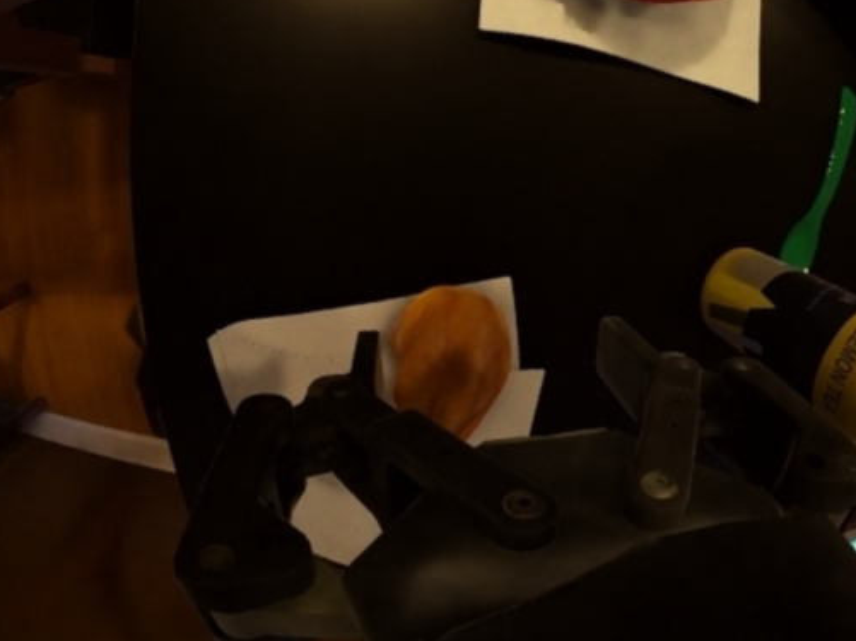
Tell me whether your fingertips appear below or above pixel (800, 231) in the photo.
Below.

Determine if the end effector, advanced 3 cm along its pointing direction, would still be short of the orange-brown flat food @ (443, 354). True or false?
True.

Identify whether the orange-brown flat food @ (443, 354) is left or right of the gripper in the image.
left

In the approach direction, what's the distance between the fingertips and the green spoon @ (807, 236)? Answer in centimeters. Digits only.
6.5

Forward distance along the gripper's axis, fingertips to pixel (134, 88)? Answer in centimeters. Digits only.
7.9

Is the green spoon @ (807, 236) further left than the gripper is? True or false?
False.

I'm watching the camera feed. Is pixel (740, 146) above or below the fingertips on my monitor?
Above.

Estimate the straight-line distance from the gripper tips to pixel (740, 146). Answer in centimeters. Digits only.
19.6

